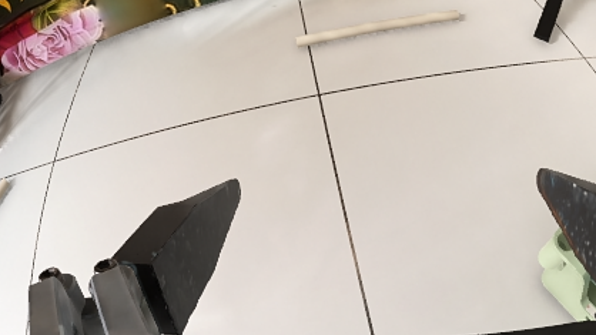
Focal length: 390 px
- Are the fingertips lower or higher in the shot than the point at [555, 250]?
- higher
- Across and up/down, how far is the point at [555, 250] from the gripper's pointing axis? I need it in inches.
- 5.3 inches right, 4.0 inches down
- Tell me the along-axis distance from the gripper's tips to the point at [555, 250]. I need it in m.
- 0.095 meters
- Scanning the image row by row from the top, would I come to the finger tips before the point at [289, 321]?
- yes
